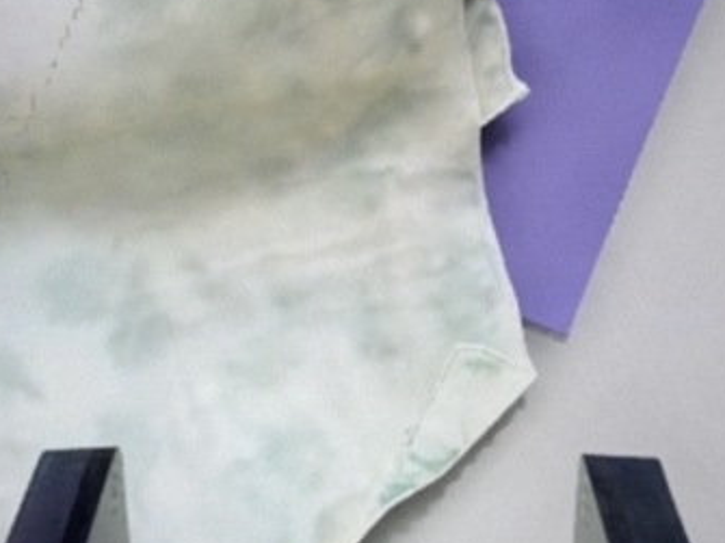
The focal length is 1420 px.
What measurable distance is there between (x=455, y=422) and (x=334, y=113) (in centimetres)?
6.1

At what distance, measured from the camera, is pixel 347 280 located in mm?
261

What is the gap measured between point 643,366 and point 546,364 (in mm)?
20

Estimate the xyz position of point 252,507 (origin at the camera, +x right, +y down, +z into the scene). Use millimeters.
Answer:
(-19, 41, 243)

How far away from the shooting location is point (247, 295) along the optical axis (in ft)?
0.844

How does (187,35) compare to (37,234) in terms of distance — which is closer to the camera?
(187,35)

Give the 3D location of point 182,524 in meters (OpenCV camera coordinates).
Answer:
(-0.031, 0.043, 0.241)

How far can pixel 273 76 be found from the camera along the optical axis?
0.755 ft

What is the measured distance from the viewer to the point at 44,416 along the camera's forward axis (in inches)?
9.37

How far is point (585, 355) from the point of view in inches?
10.90

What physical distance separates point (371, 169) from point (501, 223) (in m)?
0.030

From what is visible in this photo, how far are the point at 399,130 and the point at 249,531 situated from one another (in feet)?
0.249

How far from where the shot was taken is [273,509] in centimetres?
24.3

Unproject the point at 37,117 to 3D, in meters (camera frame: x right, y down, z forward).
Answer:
(-0.051, -0.024, 0.224)

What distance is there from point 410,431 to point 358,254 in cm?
3.4

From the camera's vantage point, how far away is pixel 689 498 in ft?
0.915

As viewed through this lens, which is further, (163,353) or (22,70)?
(163,353)

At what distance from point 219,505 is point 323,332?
38mm

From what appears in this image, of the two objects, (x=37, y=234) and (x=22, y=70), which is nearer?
(x=22, y=70)

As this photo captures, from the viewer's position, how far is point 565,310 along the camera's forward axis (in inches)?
10.77

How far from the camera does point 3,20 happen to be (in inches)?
8.48
